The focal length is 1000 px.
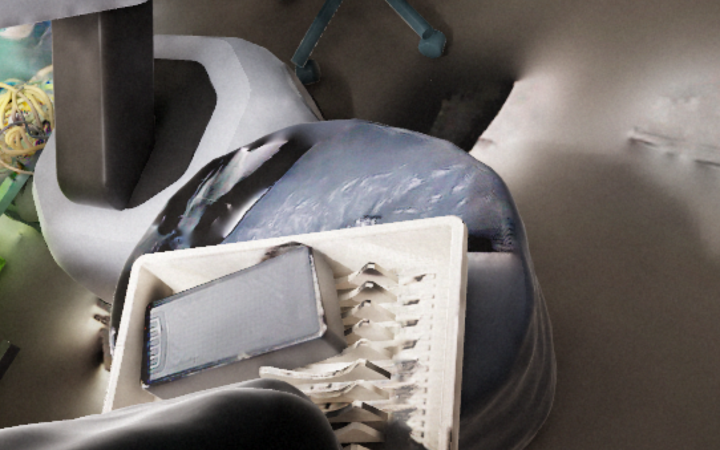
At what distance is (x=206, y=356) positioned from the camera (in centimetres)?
123.6

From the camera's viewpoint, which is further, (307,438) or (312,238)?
(312,238)

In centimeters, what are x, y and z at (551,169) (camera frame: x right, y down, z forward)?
(34.1, -9.9, 178.1)

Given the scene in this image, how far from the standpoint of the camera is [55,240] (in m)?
1.824

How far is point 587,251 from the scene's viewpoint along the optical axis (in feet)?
5.507

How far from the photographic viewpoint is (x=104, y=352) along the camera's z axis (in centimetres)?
200.4

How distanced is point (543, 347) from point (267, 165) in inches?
18.51

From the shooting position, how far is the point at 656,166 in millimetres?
1700

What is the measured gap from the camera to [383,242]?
120.8 cm

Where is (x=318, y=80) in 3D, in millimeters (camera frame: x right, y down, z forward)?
(-87, -303, 2096)

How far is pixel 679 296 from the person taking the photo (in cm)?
157.8

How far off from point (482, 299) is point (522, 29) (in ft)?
2.932

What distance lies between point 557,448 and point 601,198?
1.435ft

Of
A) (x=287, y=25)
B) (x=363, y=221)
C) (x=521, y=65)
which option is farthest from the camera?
(x=287, y=25)

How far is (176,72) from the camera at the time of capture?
185.7 cm

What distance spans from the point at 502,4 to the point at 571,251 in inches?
22.99

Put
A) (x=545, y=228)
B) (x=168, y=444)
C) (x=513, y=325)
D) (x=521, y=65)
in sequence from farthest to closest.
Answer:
(x=521, y=65) > (x=545, y=228) > (x=513, y=325) > (x=168, y=444)

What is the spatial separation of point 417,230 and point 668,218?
2.112ft

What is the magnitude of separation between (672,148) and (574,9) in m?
0.379

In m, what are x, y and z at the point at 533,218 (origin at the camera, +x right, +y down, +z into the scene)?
(0.302, -0.012, 1.750)

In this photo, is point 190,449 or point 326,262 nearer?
point 190,449

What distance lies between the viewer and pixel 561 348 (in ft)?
5.307
